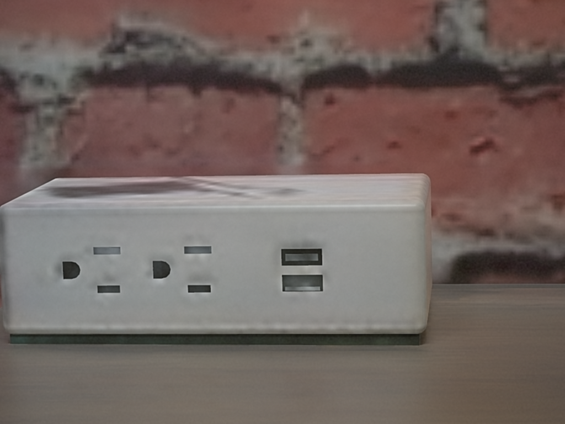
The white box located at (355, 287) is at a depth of 20 inches.
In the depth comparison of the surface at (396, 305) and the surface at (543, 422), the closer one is the surface at (543, 422).
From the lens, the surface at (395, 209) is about 20 inches away.
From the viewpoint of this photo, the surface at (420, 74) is 23 inches away.
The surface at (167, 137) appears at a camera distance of 24 inches.
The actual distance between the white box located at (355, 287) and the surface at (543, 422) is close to 4 inches.
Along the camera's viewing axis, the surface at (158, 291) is 20 inches out.
